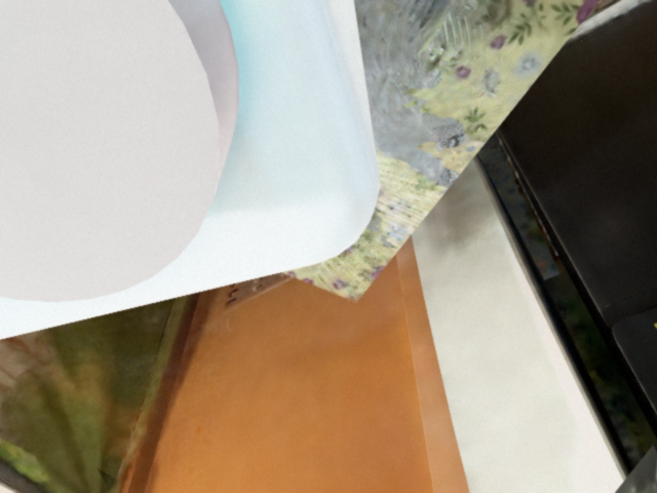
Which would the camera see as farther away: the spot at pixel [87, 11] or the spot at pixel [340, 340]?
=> Probably the spot at pixel [340, 340].
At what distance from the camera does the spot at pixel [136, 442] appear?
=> Around 1.009 m.
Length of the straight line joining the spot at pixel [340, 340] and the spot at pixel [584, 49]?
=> Close to 0.773 m.
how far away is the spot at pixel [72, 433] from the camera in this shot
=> The depth is 0.913 m.
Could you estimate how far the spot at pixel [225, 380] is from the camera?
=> Estimated at 1.045 m.
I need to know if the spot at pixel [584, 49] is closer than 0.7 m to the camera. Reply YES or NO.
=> NO.
